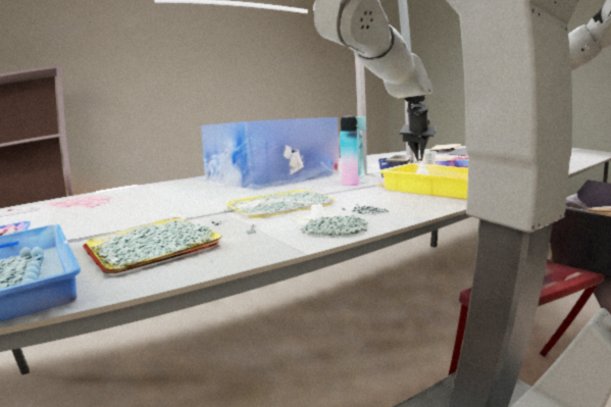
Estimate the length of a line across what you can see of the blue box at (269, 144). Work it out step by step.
Physical size: about 24.0 cm
Edge pixels: (268, 120), (272, 186)
Size in pixels = sqrt((272 - 268)^2 + (186 - 120)^2) = 66 px
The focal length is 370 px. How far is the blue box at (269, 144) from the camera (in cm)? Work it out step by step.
Distance = focal length * physical size / size in pixels = 370 * 24.0 / 66 = 134.5 cm
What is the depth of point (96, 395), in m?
1.268
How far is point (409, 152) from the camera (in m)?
1.602
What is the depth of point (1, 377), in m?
1.283
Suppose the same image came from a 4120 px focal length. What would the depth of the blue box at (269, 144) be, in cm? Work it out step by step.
Distance = focal length * physical size / size in pixels = 4120 * 24.0 / 66 = 1498.2 cm
